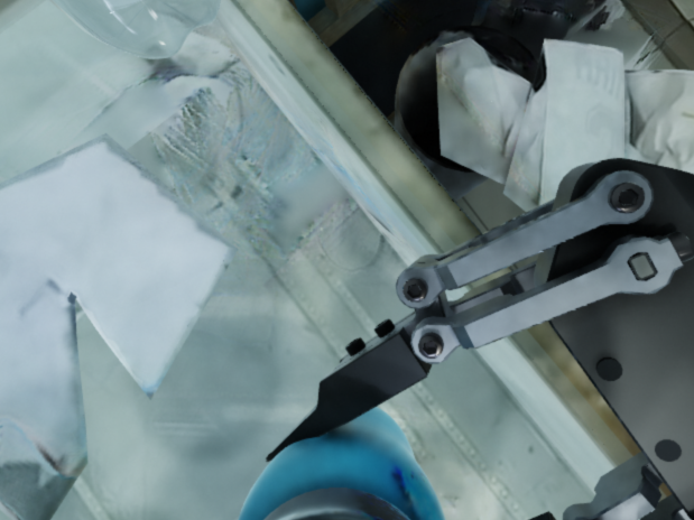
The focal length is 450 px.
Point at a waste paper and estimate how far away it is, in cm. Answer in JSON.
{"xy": [478, 118], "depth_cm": 52.5}
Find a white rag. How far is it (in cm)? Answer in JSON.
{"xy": [144, 260], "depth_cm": 17.5}
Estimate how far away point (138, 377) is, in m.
0.17
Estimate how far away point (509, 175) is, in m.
0.51
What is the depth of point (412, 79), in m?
0.68
